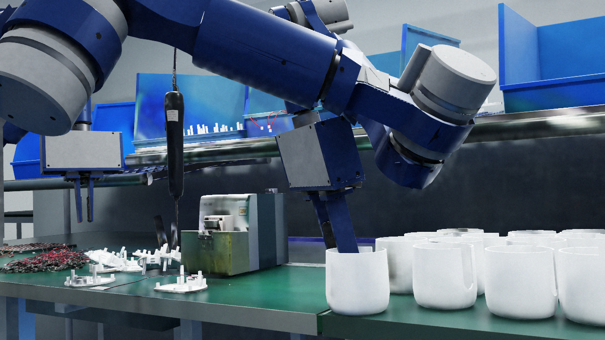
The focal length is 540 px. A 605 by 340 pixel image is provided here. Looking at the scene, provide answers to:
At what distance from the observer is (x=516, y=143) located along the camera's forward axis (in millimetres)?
1651

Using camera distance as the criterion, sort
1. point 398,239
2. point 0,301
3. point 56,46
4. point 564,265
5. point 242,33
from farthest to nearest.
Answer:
point 0,301
point 398,239
point 564,265
point 242,33
point 56,46

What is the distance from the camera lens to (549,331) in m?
0.555

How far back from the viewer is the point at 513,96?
91.7 cm

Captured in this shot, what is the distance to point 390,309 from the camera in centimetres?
68.1

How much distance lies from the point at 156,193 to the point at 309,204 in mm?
795

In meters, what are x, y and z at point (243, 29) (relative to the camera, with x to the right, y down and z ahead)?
(-0.049, -0.116, 0.449)

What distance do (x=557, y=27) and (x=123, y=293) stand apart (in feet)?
3.789

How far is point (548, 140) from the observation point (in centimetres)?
160.7

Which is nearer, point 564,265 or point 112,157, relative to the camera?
point 564,265

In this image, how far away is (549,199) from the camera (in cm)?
160.2

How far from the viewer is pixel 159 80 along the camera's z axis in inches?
58.09

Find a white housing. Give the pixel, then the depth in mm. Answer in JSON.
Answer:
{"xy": [348, 291], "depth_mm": 647}

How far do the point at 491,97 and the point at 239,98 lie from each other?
80.4 cm

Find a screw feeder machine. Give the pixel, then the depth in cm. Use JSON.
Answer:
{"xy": [262, 217], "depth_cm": 104.2}

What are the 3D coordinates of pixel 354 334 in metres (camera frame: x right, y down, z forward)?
(0.061, 0.194, 0.640)

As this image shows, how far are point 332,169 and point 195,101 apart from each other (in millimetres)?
1043

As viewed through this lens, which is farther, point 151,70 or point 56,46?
point 151,70

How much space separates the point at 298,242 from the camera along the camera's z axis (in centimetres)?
166.1
